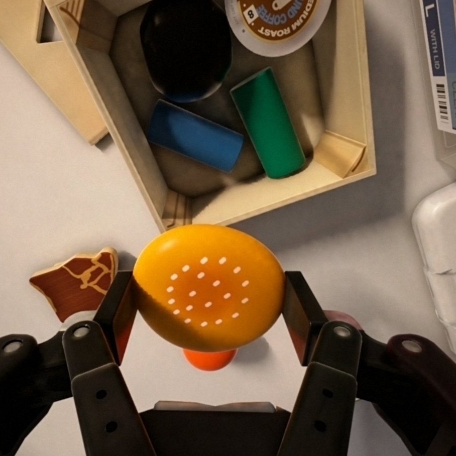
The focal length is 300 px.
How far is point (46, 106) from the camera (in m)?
0.213
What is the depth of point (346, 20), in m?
0.142
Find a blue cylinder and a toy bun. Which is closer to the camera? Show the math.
Blue cylinder: pixel (174, 137), depth ≈ 18.8 cm
Toy bun: pixel (243, 281), depth ≈ 12.4 cm
Depths: 12.4 < 18.8
Closer: toy bun
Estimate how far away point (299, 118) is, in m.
0.209
